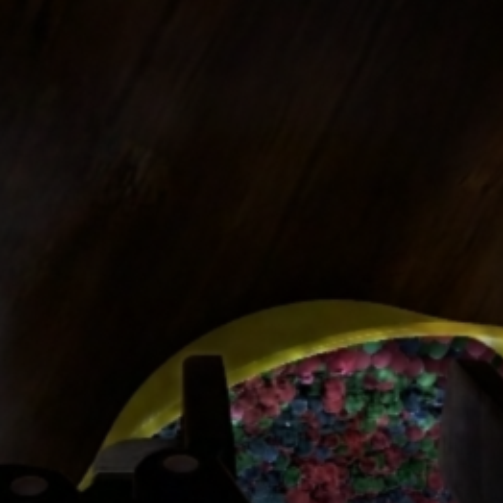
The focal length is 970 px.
The lateral offset of the small colorful balls at (388, 367) from the gripper fingertips is 2.7 cm to the right.
The gap between the jaw tips and the spot at pixel (313, 104) is about 10.2 cm.
The small colorful balls at (388, 367) lies ahead of the gripper tips, along the gripper axis, by 7.0 cm.
